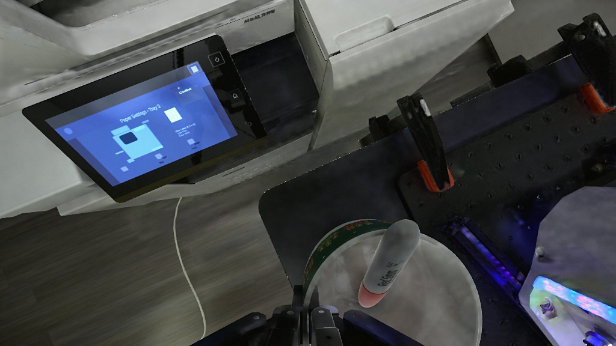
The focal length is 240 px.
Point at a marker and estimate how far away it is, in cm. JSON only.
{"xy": [406, 232], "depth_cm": 13.3}
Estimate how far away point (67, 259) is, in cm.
132.8
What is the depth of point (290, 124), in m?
0.651
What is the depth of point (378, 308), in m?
0.234
